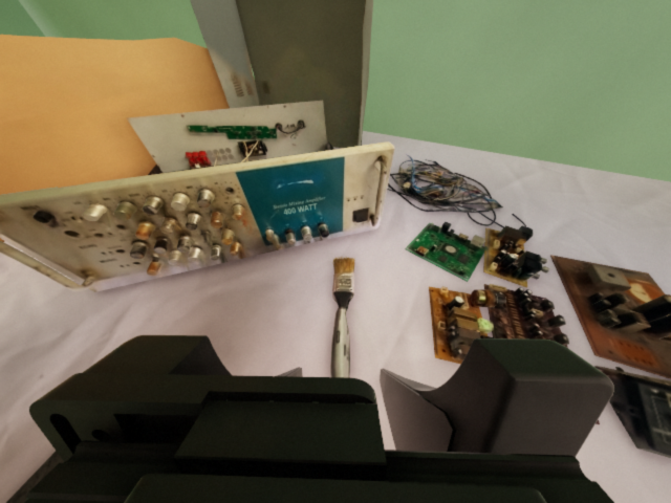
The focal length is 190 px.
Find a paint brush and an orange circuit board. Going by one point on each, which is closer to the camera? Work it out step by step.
Paint brush: pixel (345, 279), depth ≈ 27.7 cm
Orange circuit board: pixel (466, 322), depth ≈ 21.8 cm
Comparison: 21.8 < 27.7
Answer: orange circuit board
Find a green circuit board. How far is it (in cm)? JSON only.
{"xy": [454, 259], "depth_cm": 30.9}
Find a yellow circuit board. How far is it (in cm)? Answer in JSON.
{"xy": [526, 266], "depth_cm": 26.6}
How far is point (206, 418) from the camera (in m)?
0.031
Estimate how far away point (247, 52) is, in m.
0.589
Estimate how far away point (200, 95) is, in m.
0.537
